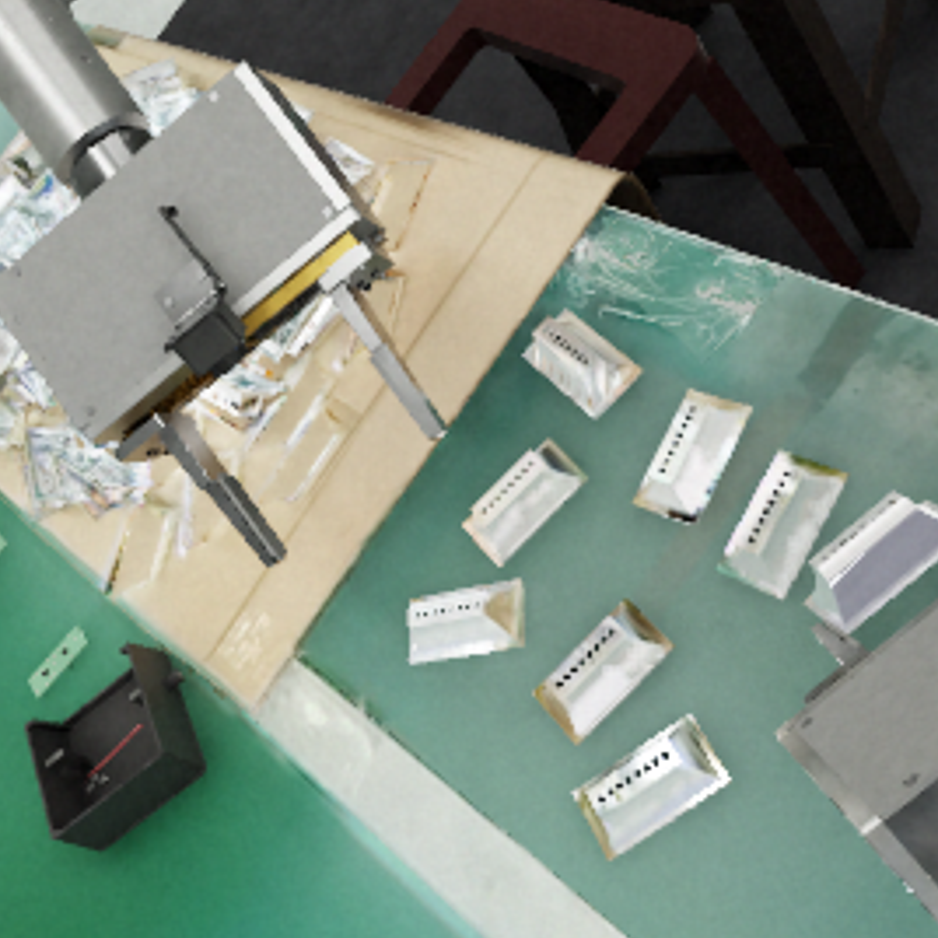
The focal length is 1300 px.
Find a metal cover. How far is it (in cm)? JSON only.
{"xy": [873, 561], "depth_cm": 49.0}
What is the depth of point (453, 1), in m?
2.026
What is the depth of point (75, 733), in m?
0.755
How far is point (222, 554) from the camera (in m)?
0.747
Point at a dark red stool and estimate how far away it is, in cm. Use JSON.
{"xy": [491, 8], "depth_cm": 130.5}
